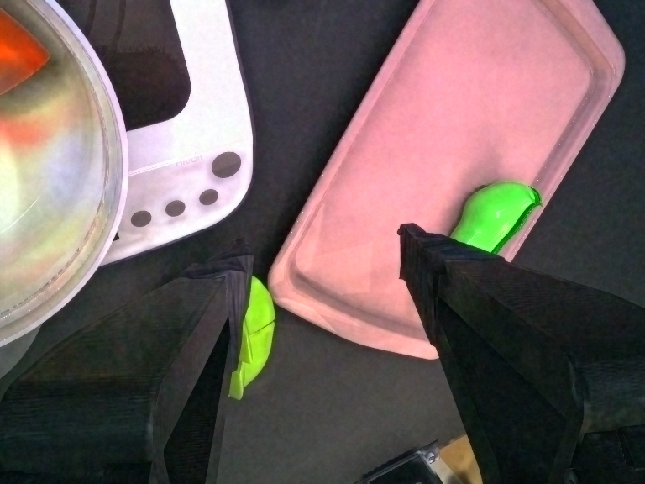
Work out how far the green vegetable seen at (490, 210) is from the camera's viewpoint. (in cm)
32.3 centimetres
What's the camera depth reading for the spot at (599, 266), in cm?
42.9 centimetres
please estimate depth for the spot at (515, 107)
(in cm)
33.2 centimetres
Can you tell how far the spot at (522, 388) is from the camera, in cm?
11.5 centimetres
